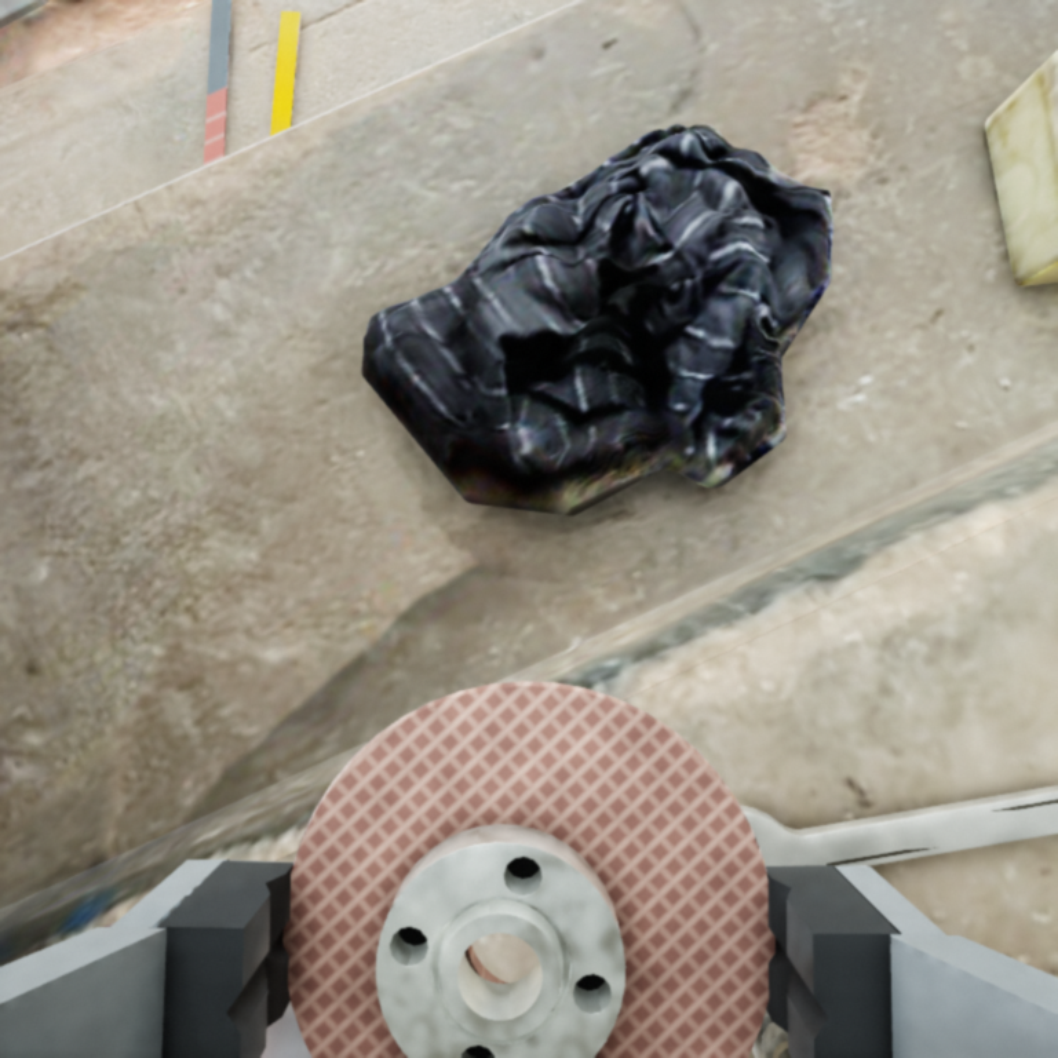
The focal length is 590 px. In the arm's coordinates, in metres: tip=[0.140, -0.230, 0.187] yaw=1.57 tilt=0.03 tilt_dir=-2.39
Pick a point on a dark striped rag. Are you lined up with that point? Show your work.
Dark striped rag: at (639, 274)
Spot straight below the gripper: (534, 717)
Error right in the picture ≈ 0.035 m
Error up in the picture ≈ 0.145 m
Picture right, in the arm's axes = (cos(yaw), sin(yaw)) = (cos(1.57), sin(1.57)) = (0.001, 1.000)
Picture up, in the arm's axes = (-sin(yaw), cos(yaw)) = (-1.000, 0.001)
Move = error right · picture right + error up · picture up = 0.035 · (0.001, 1.000) + 0.145 · (-1.000, 0.001) = (-0.145, 0.035) m
Goal = tip + move = (0.140, -0.230) + (-0.145, 0.035) = (-0.005, -0.195) m
Distance to move = √((-0.145)² + 0.035²) = 0.149 m
Lined up (within 0.02 m)? 0.149 ≥ 0.02, so no
